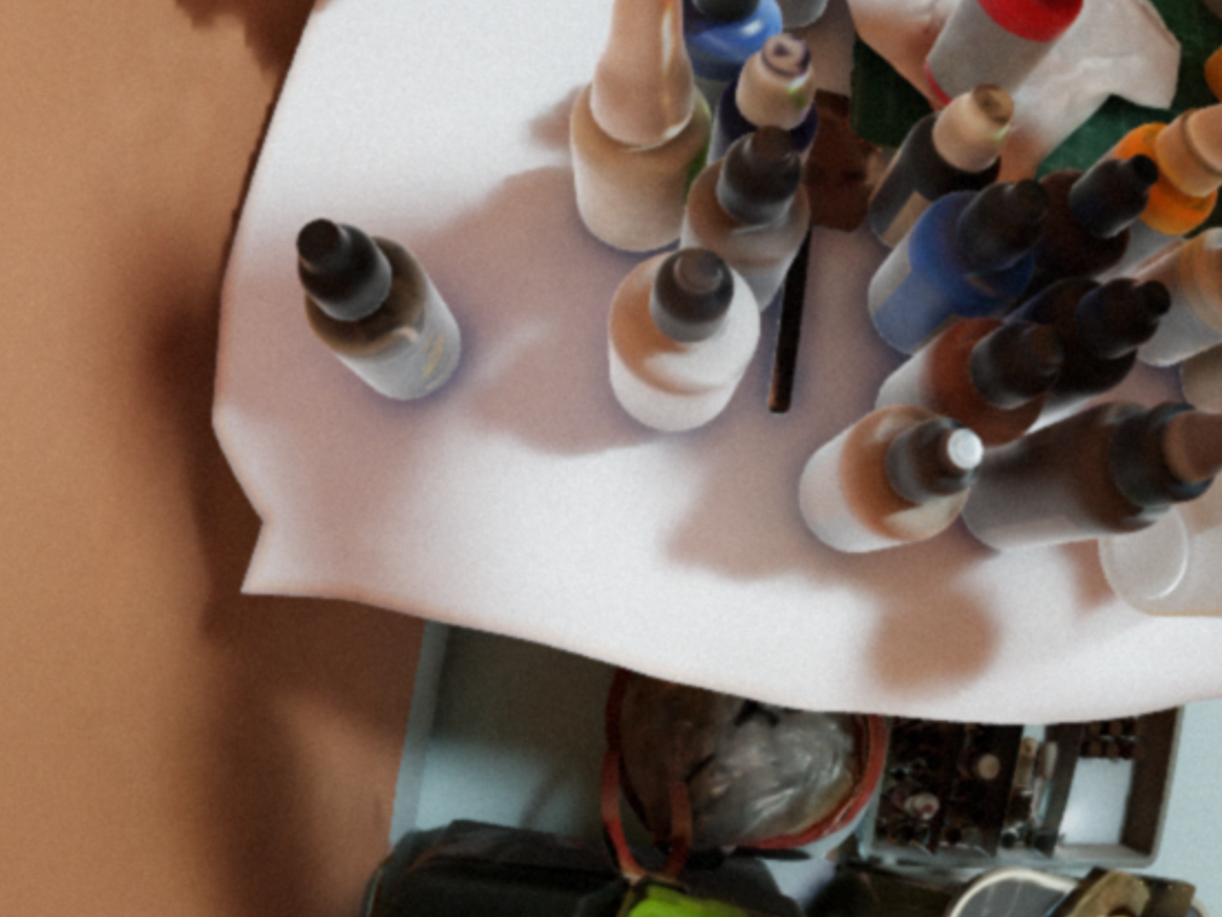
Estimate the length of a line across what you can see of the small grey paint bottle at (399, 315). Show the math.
Physical span ~ 3.1 cm
Edge pixels: (344, 362), (434, 287)
Span in pixels = sqrt((434 - 344)**2 + (362 - 287)**2) = 117 px
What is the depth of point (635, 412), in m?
0.250
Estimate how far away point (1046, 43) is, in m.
0.212
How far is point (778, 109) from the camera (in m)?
0.204
